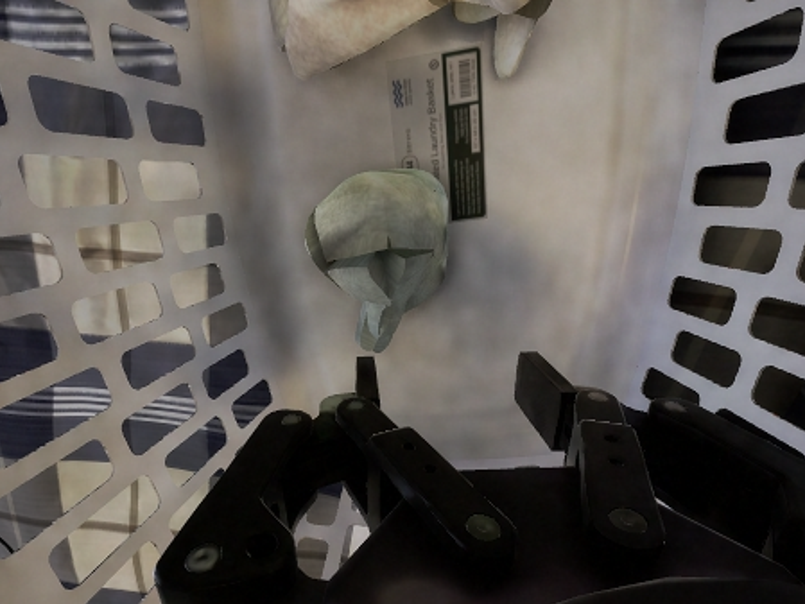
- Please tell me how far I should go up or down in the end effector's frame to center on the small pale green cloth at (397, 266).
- up by 2.3 cm
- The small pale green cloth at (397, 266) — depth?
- 26.9 cm
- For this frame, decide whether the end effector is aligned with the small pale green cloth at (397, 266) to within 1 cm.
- no
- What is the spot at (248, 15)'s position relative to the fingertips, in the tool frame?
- left by 10.5 cm, then up by 17.3 cm, then forward by 20.0 cm
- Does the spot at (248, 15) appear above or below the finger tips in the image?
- above
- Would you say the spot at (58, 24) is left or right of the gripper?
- left
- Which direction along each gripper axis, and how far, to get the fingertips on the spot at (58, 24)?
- left by 25.6 cm, then up by 17.9 cm, then forward by 24.5 cm
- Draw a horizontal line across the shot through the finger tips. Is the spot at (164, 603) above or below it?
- below
